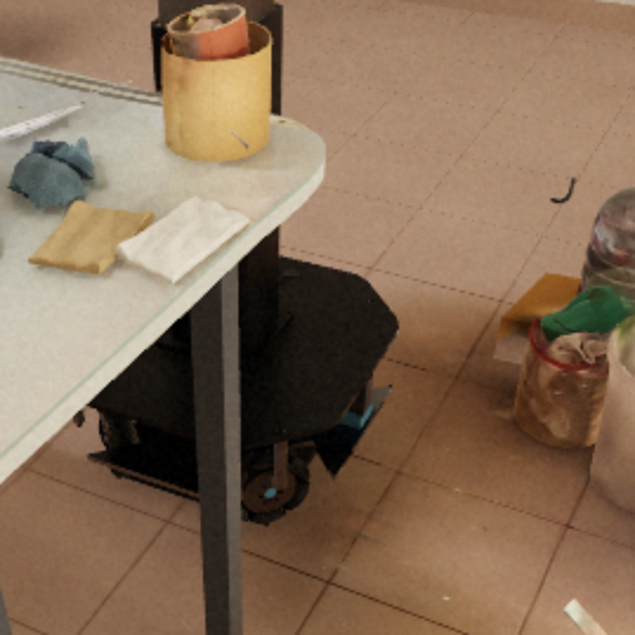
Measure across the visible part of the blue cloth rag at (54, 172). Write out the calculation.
True size: about 8.6 cm
Opposite edges: (11, 178), (96, 168)
Apparent size = sqrt((96 - 11)^2 + (178 - 168)^2) = 86 px
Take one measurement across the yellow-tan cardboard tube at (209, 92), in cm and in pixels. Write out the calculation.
True size: about 10.8 cm
Opposite edges: (163, 92), (271, 92)
Apparent size = 271 - 163 = 108 px
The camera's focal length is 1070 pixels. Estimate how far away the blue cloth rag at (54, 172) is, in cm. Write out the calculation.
Depth = focal length * true size / apparent size = 1070 * 8.6 / 86 = 107.0 cm
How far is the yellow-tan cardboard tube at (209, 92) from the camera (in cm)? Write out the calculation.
Depth = focal length * true size / apparent size = 1070 * 10.8 / 108 = 107.0 cm
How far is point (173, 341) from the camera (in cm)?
177.3
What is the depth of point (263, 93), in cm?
106.8
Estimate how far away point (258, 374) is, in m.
1.72
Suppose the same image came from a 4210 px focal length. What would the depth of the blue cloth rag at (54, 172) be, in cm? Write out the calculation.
Depth = focal length * true size / apparent size = 4210 * 8.6 / 86 = 421.0 cm
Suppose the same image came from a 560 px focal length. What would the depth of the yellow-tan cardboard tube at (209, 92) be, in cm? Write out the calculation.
Depth = focal length * true size / apparent size = 560 * 10.8 / 108 = 56.0 cm
